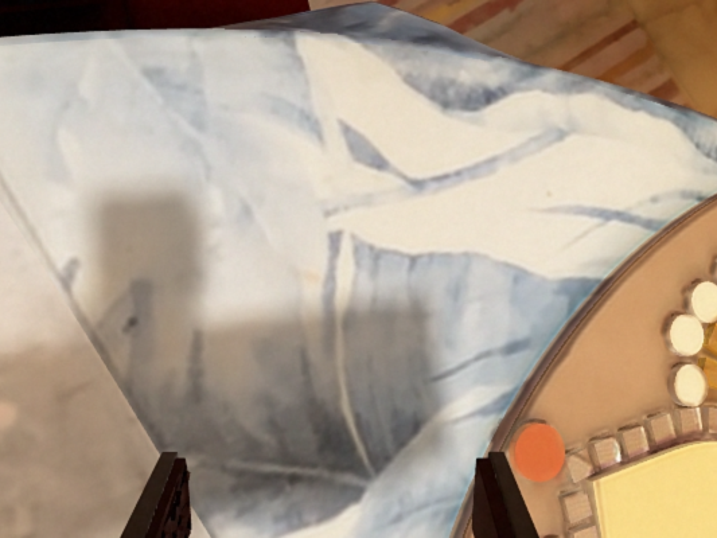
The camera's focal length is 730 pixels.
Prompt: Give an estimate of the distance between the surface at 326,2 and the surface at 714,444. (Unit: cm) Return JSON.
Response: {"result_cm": 94.9}

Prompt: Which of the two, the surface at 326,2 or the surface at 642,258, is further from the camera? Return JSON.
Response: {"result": "surface at 326,2"}

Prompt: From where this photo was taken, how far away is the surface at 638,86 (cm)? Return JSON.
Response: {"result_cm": 124.2}

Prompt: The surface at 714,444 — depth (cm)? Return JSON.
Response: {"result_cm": 26.3}

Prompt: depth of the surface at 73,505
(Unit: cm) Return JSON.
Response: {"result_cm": 20.5}

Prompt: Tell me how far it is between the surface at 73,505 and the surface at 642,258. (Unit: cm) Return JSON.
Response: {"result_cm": 20.5}

